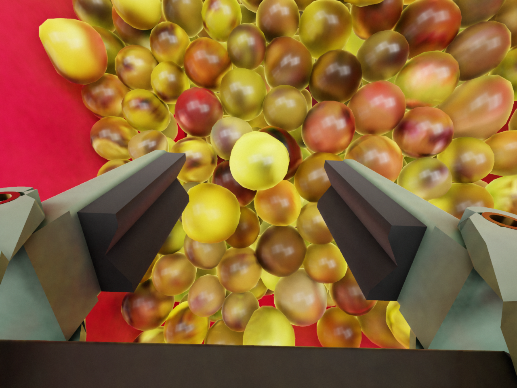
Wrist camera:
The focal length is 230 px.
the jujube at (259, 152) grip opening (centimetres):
3
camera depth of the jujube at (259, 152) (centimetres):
12
